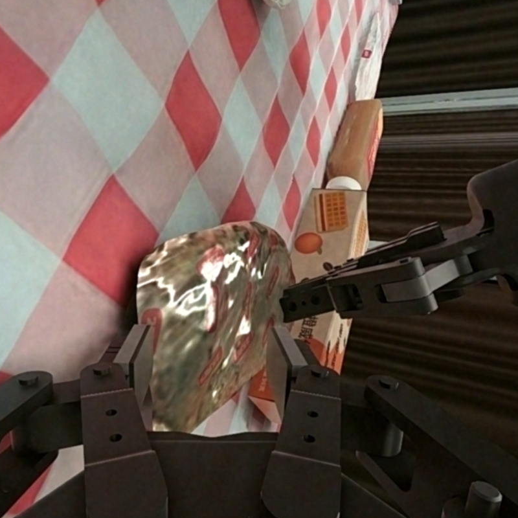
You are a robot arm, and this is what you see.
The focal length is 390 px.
Is the point at (184,287) within 0.013 meters of the gripper's line of approach?
No
Is the point at (223,179) within 0.04 meters of the gripper's line of approach?
No
Please say distance from gripper finger tip until the brown juice bottle at (355,144).
The brown juice bottle at (355,144) is located 0.370 meters from the end effector's fingertips.
Align with the point at (333,155): left or right?
Relative to my fingers, the point at (333,155) is on my right.
wrist cam says up or down from the tool axis for the point at (333,155)?
Seen from the hand camera, aiming at the point at (333,155) calls for a shift up.
What's the camera depth reading for the point at (333,155)?
The distance from the camera to the point at (333,155) is 0.441 meters.
Distance from the jaw tips to the point at (223,179) along the approach axis?
For the fingertips to be even with the point at (223,179), the arm must advance 0.086 meters.
